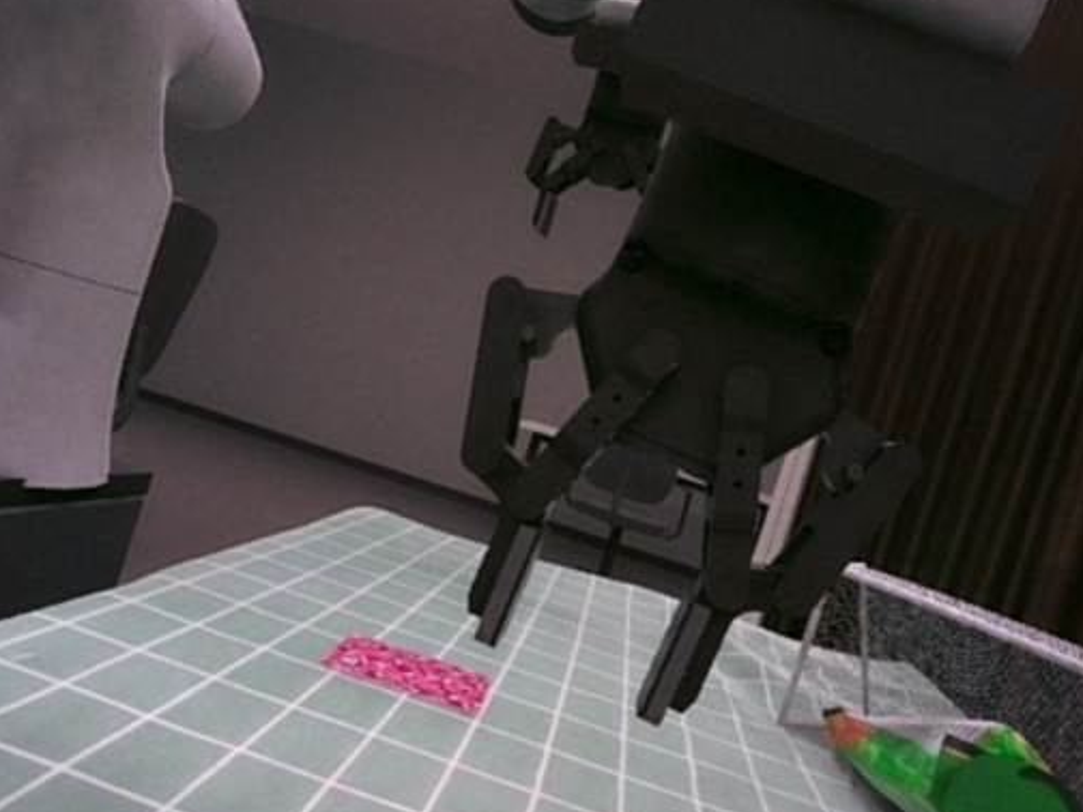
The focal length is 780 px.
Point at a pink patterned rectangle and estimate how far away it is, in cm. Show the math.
Pixel: (439, 675)
Edges: (335, 648), (485, 696)
Apparent span = sqrt((485 - 335)^2 + (696 - 648)^2) = 157 px
True span ≈ 8.6 cm
Distance from the camera = focal length * true span / apparent span = 780 * 8.6 / 157 = 42.7 cm
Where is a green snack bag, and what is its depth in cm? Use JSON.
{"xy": [1019, 795], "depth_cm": 36.0}
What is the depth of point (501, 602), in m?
0.23
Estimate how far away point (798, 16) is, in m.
0.16
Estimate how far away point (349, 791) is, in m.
0.30
